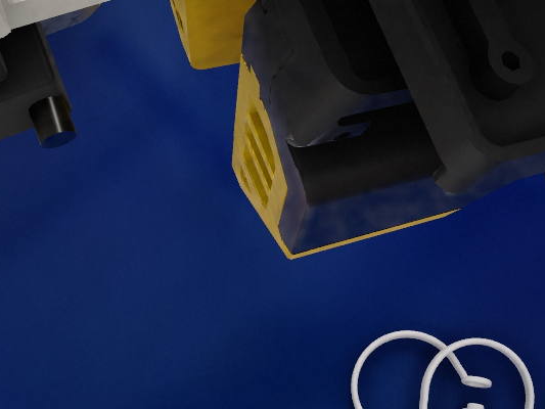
depth reading for the white plastic curtain ring at (354, 384): 483 mm
range to the surface at (75, 315): 492 mm
range to the surface at (215, 61): 239 mm
the surface at (494, 312) observed depth: 499 mm
the surface at (147, 114) depth estimate: 516 mm
the surface at (18, 196) camera distance: 504 mm
the surface at (82, 305) camera distance: 493 mm
the surface at (494, 312) distance from the surface at (75, 315): 172 mm
